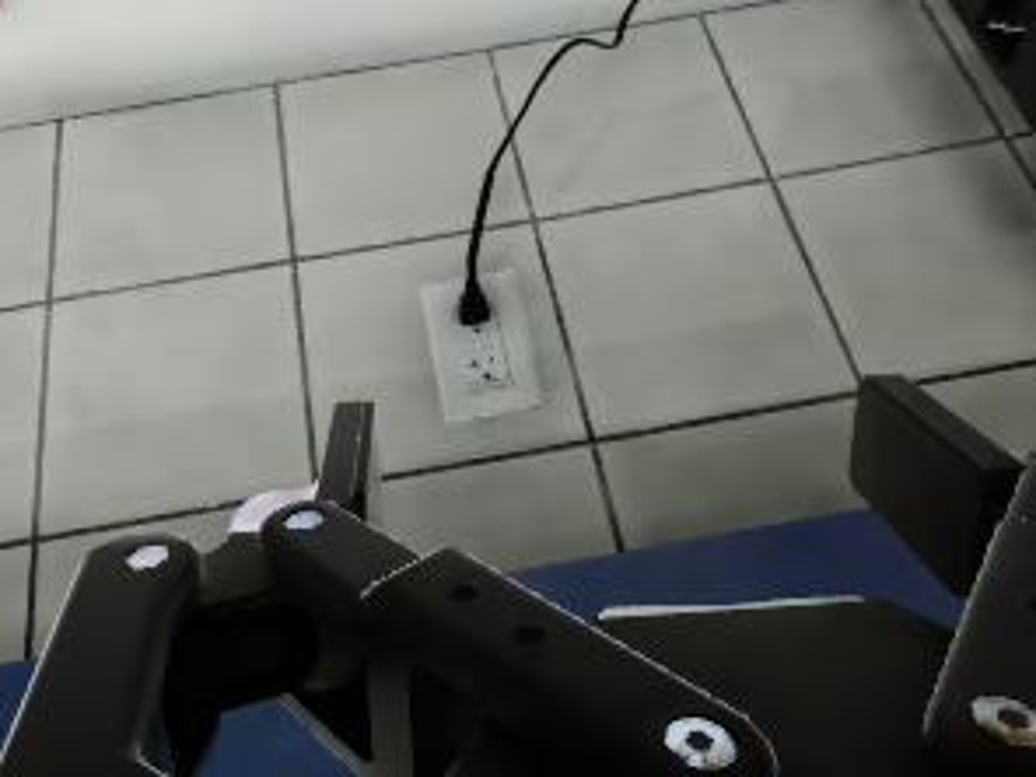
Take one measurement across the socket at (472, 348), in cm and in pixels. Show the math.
Physical size ~ 7.2 cm
Edges: (434, 356), (528, 339)
Apparent size = sqrt((528 - 434)**2 + (356 - 339)**2) = 96 px
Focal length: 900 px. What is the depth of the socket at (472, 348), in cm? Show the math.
Distance = focal length * physical size / apparent size = 900 * 7.2 / 96 = 67.5 cm
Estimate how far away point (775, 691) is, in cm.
8.6
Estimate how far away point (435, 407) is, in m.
0.671
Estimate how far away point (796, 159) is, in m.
0.761
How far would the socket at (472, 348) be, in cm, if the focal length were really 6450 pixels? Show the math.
Distance = focal length * physical size / apparent size = 6450 * 7.2 / 96 = 483.8 cm
